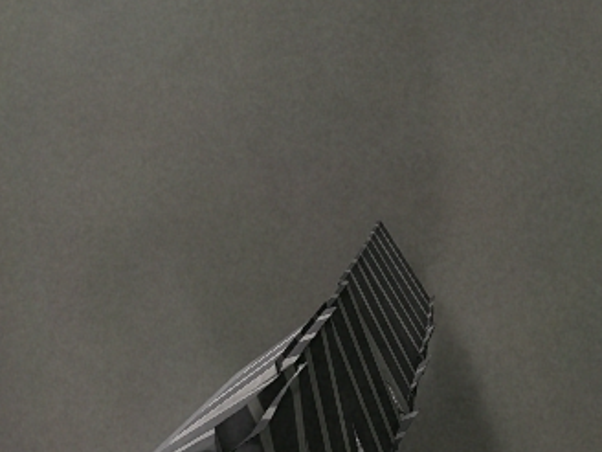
### Depth of the spot at pixel (81, 214) from the viewer? Answer in a sentence.
The spot at pixel (81, 214) appears at a camera distance of 68.7 cm.

### Estimate the distance that separates the spot at pixel (142, 15) and the spot at pixel (439, 180). Answer in a sentence.
The actual distance between the spot at pixel (142, 15) and the spot at pixel (439, 180) is close to 29.2 cm.

### For this image, determine the depth of the spot at pixel (85, 173). Answer in a sentence.
By my estimate, the spot at pixel (85, 173) is 69.2 cm from the camera.

### If you measured straight from the spot at pixel (107, 107) to the spot at pixel (85, 173) with a ruler, what would you get? Answer in a sentence.
distance from the spot at pixel (107, 107) to the spot at pixel (85, 173) is roughly 6.0 cm

### Now find how far the spot at pixel (441, 278) is from the spot at pixel (81, 214). Answer in a sentence.
The Euclidean distance from the spot at pixel (81, 214) to the spot at pixel (441, 278) measures 30.5 cm.

